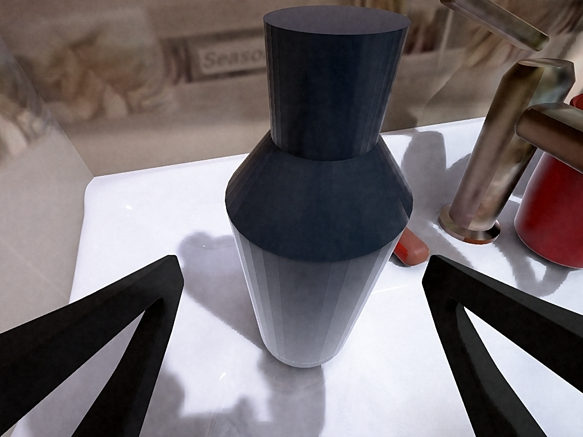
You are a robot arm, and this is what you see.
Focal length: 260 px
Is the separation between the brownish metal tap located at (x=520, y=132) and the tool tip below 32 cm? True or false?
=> true
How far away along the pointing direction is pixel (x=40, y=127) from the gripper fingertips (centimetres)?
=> 11 cm
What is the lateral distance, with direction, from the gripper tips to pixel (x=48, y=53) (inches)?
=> left by 6 in
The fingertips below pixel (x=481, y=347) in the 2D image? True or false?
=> false
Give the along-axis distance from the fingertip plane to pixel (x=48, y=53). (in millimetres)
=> 122 mm
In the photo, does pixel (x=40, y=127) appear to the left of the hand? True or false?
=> true
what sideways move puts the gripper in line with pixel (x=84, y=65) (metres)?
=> left by 0.14 m
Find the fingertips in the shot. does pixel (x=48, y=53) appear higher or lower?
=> higher
